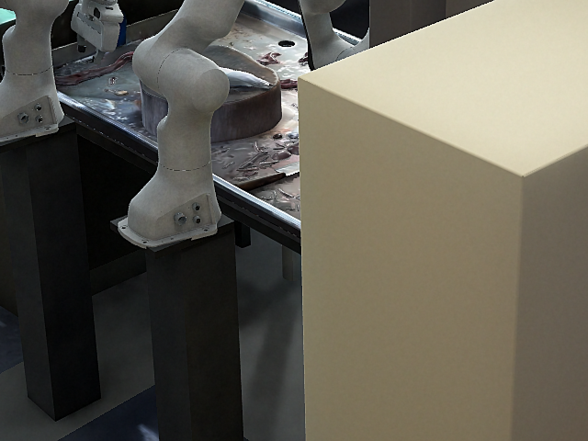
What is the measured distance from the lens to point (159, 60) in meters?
3.48

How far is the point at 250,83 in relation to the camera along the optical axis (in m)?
4.16

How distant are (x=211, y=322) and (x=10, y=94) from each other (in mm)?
759

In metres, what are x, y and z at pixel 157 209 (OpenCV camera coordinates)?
(-0.282, -0.024, 3.552)

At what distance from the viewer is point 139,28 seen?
468.4cm

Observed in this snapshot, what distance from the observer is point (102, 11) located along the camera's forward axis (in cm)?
433.7

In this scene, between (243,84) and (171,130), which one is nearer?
(171,130)

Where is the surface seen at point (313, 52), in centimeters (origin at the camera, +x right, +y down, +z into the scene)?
(4.4, -37.4, 383.0)

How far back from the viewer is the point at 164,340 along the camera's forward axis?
12.400 ft

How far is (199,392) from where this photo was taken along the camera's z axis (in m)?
3.79

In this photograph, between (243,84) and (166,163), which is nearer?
(166,163)

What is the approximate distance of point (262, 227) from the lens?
151.53 inches

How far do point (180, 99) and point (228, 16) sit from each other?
19.6 centimetres

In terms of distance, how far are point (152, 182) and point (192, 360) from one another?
416 millimetres

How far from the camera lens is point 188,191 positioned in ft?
11.70

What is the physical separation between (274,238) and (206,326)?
262mm

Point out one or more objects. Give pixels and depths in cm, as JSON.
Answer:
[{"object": "silver fish", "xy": [252, 84], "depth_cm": 415.8}, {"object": "long steel knife", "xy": [248, 186], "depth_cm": 389.4}, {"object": "reddish fish scrap", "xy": [121, 62], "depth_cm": 455.1}]

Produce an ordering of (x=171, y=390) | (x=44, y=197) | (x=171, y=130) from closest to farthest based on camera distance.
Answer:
(x=171, y=130) < (x=171, y=390) < (x=44, y=197)
